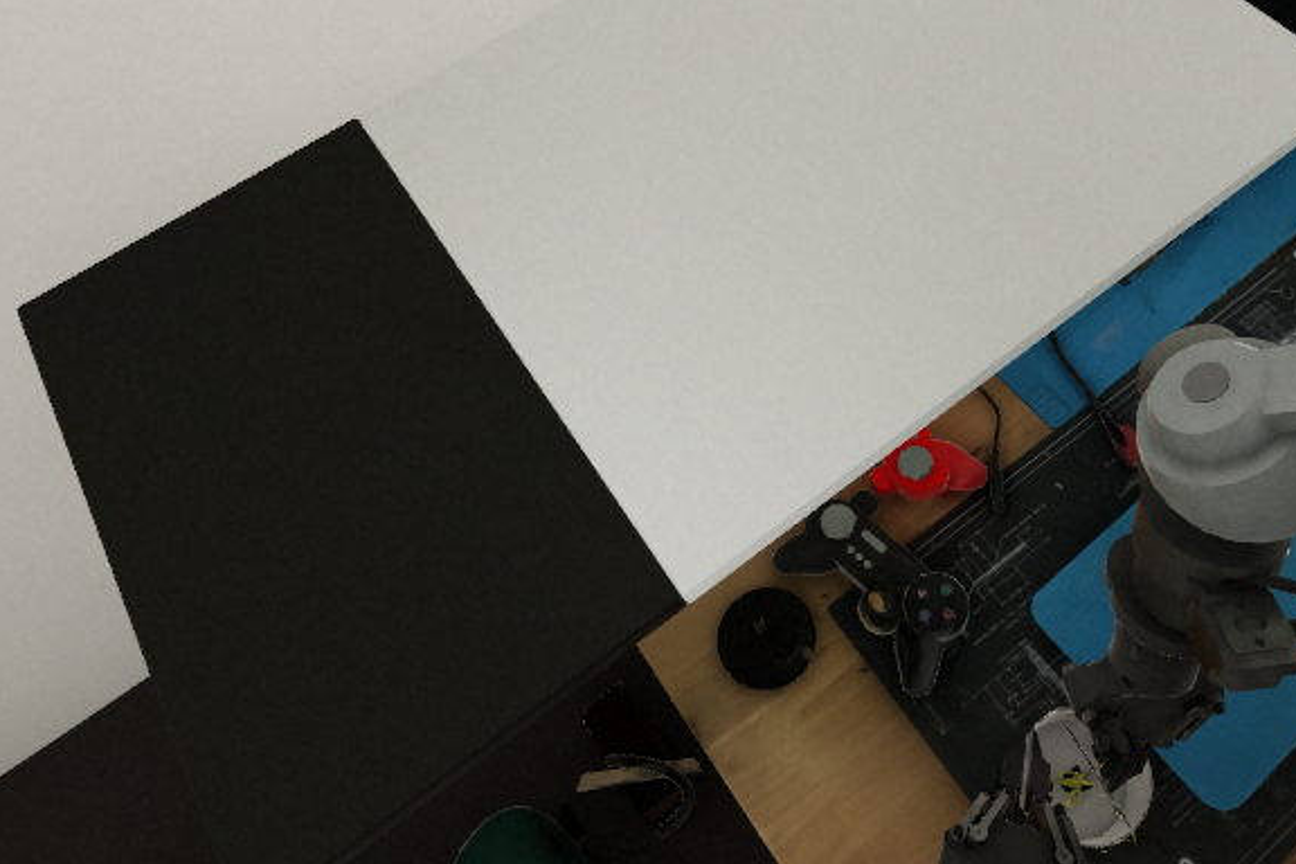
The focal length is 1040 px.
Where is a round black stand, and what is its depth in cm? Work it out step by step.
Location: (759, 651)
Edge pixels: (767, 587), (767, 690)
Size in the image = 690 - 587 = 103 px
Real size ~ 8.0 cm
Depth = focal length * real size / size in the image = 1040 * 8.0 / 103 = 80.8 cm
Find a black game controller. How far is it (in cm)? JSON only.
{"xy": [885, 577], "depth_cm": 82.7}
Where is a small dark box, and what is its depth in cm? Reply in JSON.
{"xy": [649, 775], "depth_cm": 82.9}
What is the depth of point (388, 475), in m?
0.578
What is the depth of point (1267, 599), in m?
0.512
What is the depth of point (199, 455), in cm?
59.5
